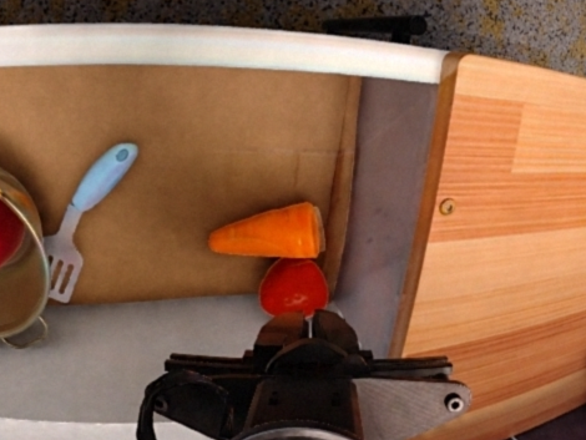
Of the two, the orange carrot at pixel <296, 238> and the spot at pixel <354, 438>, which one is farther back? The orange carrot at pixel <296, 238> is more distant.
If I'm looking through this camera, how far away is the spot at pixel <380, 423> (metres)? Somewhere near 0.126 metres.
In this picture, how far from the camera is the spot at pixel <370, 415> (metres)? About 0.126 metres.
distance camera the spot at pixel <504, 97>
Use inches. Roughly 6.2 inches.
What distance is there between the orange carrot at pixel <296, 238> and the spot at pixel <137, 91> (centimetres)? They're about 11.0 centimetres apart.
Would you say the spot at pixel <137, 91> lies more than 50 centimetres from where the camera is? no
